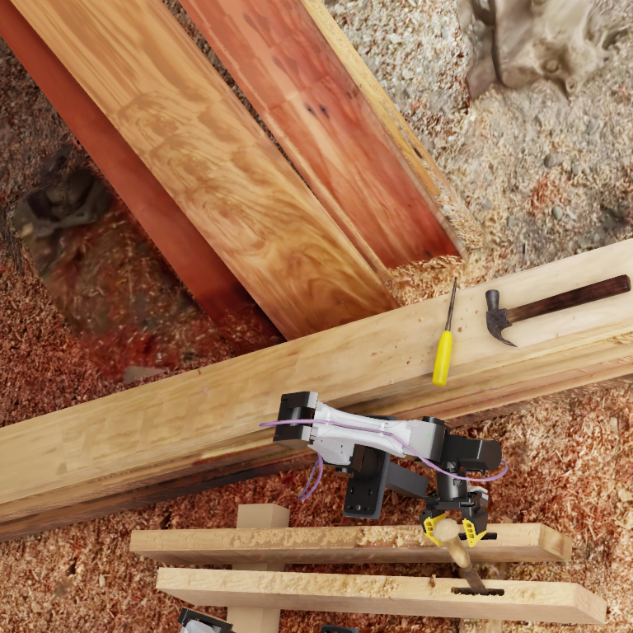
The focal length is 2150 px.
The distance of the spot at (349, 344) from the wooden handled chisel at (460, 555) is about 58 centimetres.
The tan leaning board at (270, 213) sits 446 centimetres from the camera.
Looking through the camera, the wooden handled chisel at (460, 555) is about 400 centimetres away.
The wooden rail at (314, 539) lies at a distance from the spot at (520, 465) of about 44 centimetres.
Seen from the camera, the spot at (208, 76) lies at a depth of 425 centimetres.
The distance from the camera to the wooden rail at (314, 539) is 433 centimetres.
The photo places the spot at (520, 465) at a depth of 436 centimetres.
